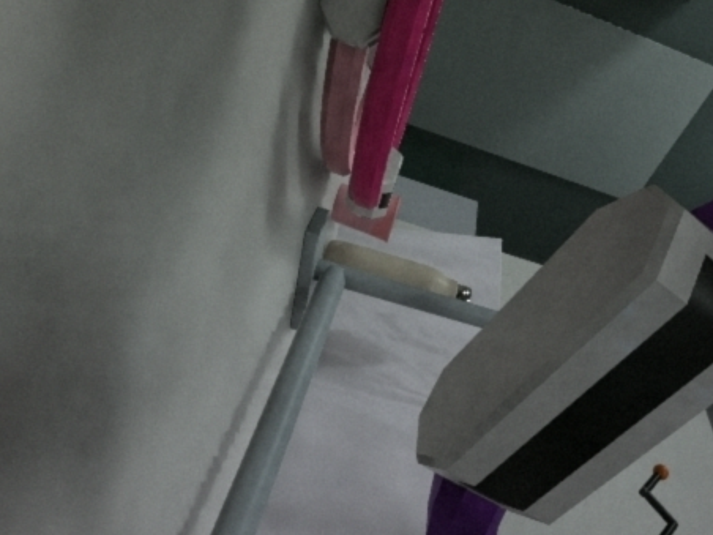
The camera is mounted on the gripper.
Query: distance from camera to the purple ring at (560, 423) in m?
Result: 0.101
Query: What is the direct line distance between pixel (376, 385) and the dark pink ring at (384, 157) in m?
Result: 0.470
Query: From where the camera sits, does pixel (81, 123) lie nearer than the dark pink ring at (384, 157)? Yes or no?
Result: yes
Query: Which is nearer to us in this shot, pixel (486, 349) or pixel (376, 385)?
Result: pixel (486, 349)
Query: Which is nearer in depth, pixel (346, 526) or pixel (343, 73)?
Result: pixel (343, 73)
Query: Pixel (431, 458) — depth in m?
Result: 0.120
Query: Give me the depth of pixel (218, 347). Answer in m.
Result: 0.305
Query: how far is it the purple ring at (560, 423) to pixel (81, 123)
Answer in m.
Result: 0.129
